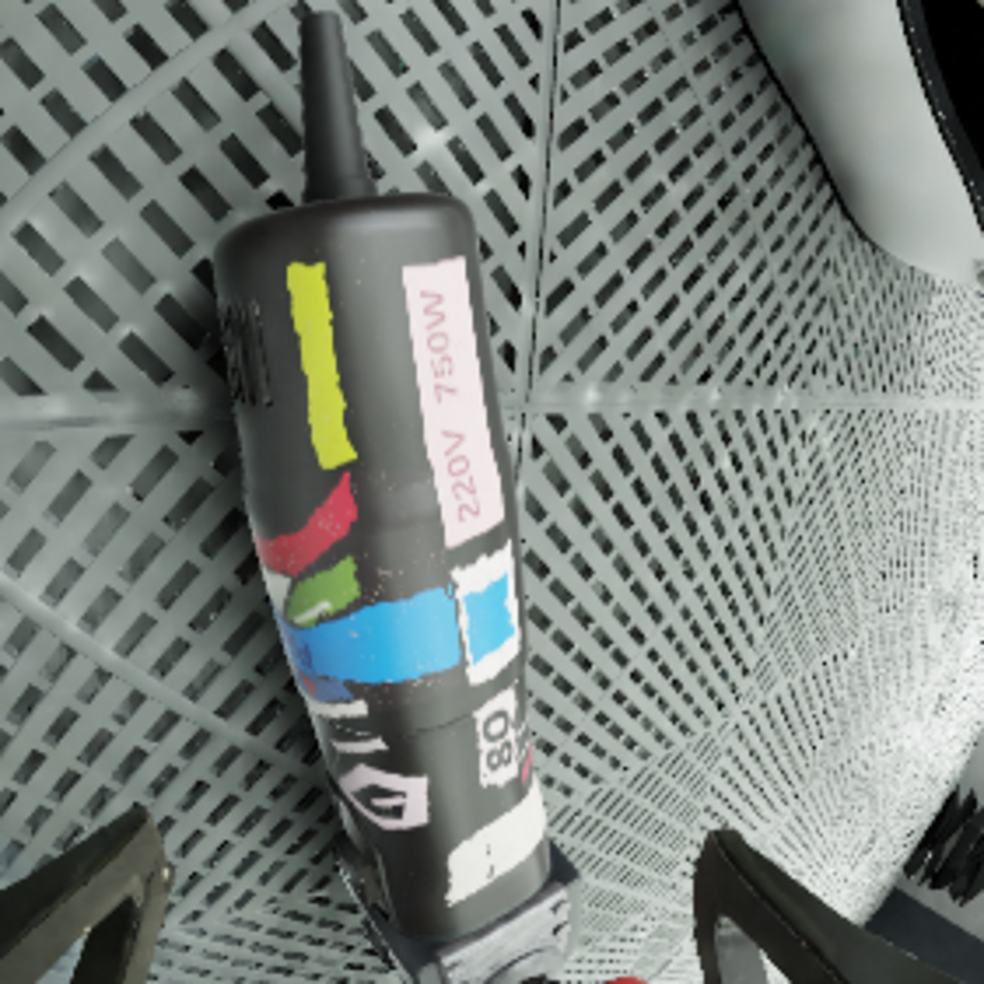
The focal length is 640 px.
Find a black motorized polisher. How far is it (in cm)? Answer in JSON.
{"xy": [435, 796], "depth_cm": 14.6}
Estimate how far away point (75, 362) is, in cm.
14.1
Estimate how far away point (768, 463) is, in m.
0.300
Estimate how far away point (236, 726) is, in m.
0.183
